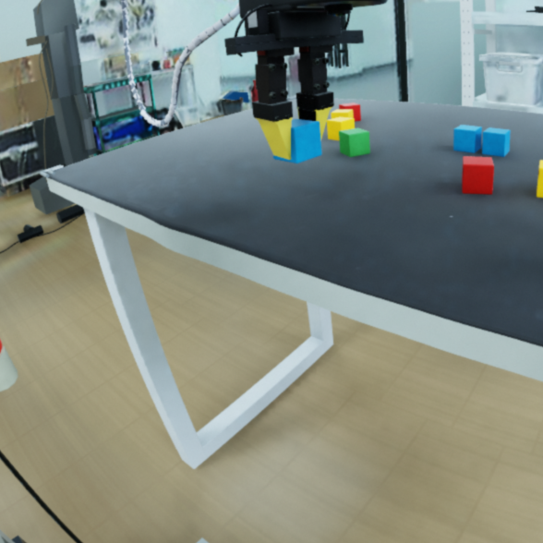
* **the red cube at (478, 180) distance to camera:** 37 centimetres.
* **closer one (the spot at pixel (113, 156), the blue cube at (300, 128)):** The blue cube at (300, 128).
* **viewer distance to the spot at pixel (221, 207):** 43 centimetres.
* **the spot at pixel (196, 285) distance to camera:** 181 centimetres.
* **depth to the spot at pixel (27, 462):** 105 centimetres.
